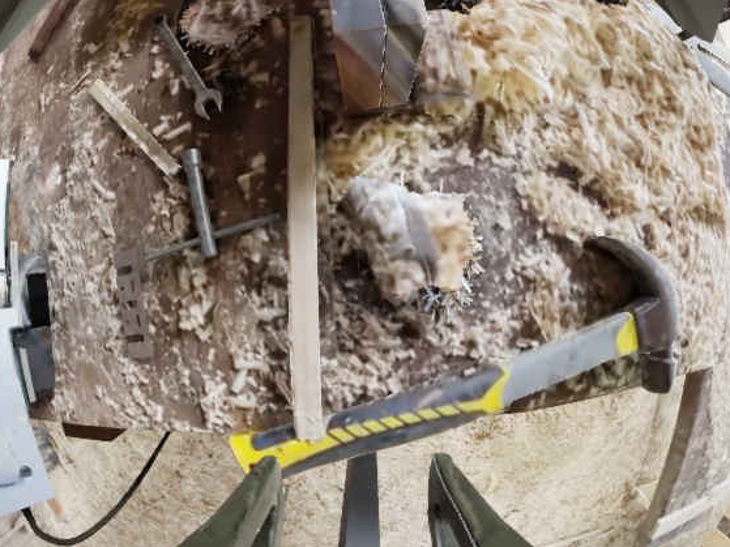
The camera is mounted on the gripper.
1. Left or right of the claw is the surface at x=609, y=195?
Right.
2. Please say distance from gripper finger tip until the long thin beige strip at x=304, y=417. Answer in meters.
0.120 m.
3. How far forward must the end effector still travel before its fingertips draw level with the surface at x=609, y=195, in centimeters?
15.5 cm.
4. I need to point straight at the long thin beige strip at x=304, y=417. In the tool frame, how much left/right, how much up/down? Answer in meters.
0.030 m to the left, 0.069 m down.
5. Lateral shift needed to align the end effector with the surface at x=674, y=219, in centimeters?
26.5 cm to the right.
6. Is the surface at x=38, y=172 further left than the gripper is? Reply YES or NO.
YES.
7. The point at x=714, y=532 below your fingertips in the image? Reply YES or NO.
YES.
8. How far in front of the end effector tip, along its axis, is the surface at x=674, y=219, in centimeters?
14.7 cm.
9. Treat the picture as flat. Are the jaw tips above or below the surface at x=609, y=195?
Below.
